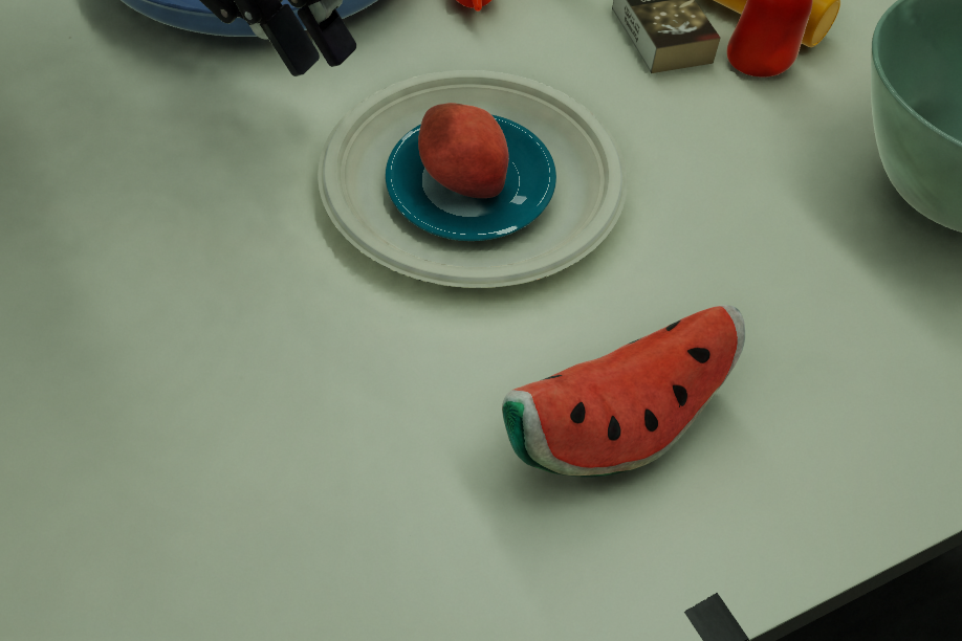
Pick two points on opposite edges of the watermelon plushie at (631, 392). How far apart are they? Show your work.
Real size ≈ 5.4 cm
Edges: (614, 350), (659, 457)
Size in the image = √((659 - 614)² + (457 - 350)²) = 116 px
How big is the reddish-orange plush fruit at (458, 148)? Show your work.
Real size ≈ 5.1 cm
Edges: (418, 141), (508, 158)
Size in the image = √((508 - 418)² + (158 - 141)²) = 92 px
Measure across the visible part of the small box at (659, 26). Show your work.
Real size ≈ 4.9 cm
Edges: (633, 43), (697, 4)
Size in the image = √((697 - 633)² + (43 - 4)²) = 75 px
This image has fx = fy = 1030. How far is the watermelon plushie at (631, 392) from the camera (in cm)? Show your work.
Distance from the camera = focal length · real size / size in the image = 1030 · 5.4 / 116 = 47.9 cm
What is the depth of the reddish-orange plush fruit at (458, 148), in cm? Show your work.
Distance from the camera = focal length · real size / size in the image = 1030 · 5.1 / 92 = 57.1 cm
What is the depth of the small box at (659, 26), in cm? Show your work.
Distance from the camera = focal length · real size / size in the image = 1030 · 4.9 / 75 = 67.3 cm
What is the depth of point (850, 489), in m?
0.487
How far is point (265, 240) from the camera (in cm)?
58.3
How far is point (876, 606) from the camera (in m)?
1.254
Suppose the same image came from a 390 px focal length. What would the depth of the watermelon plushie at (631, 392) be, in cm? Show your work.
Distance from the camera = focal length · real size / size in the image = 390 · 5.4 / 116 = 18.2 cm
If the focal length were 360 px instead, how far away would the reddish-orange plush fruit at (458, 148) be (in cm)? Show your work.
Distance from the camera = focal length · real size / size in the image = 360 · 5.1 / 92 = 20.0 cm
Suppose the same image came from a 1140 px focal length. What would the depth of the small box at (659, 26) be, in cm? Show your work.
Distance from the camera = focal length · real size / size in the image = 1140 · 4.9 / 75 = 74.5 cm
